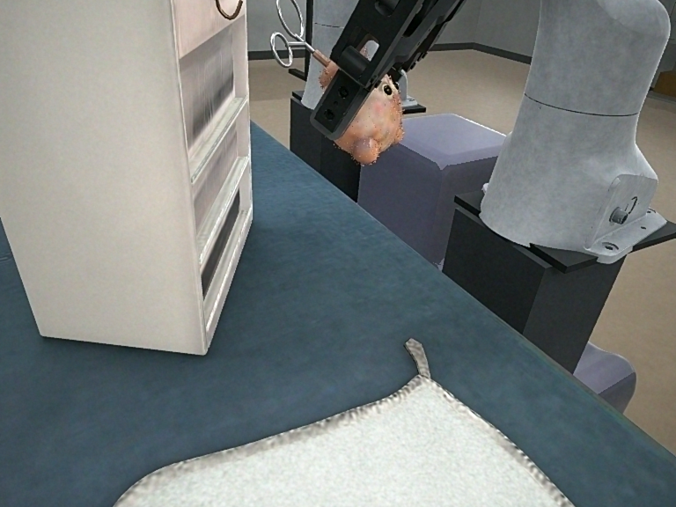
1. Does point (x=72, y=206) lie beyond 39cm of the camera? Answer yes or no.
no
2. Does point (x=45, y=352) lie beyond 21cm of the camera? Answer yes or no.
yes
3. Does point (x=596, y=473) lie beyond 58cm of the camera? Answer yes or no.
no
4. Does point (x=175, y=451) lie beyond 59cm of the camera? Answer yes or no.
no
